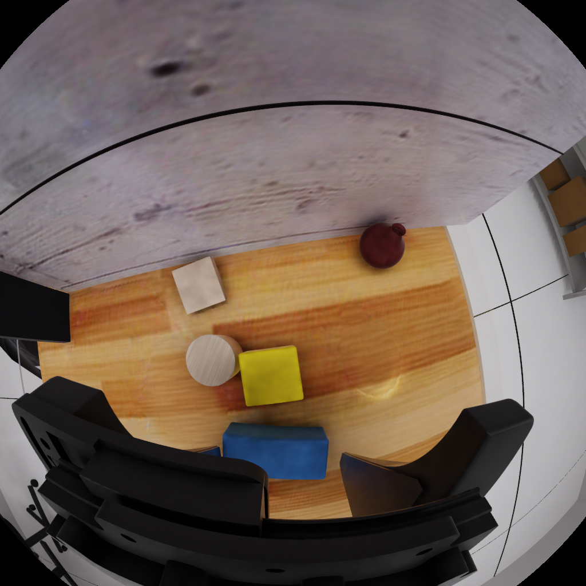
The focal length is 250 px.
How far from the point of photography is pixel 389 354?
17.0cm

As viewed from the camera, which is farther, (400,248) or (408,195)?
(400,248)

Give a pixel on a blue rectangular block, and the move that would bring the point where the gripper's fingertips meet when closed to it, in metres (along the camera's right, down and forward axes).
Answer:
(242,439), offset (-0.023, -0.013, 0.000)

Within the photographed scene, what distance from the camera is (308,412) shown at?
16.1 centimetres

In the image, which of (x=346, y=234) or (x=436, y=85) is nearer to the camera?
(x=436, y=85)

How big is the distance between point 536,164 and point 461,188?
0.192ft

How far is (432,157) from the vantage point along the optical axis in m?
0.09

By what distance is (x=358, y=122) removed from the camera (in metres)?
0.07

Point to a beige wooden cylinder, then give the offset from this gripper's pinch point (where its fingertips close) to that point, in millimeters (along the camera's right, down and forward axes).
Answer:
(212, 353), offset (-39, -65, 7)

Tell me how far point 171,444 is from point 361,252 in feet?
0.65

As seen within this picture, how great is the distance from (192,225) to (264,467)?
0.15 meters

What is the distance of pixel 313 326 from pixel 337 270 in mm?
44

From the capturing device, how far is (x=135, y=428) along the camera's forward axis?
0.15m

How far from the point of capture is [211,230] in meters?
0.14

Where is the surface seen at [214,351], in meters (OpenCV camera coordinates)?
(-0.045, 0.033, 0.139)

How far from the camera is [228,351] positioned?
13.9cm

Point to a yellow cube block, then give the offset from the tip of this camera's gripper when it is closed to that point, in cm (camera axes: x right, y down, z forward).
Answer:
[261,371], offset (-1.0, -5.6, 0.3)

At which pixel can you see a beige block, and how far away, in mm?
[199,295], 161 mm

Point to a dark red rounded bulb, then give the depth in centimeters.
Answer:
[375,247], 15.3 centimeters

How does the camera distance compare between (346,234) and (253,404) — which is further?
(346,234)

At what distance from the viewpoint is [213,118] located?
0.199 ft

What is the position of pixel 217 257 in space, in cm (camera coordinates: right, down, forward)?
(-5.5, -2.6, 17.8)
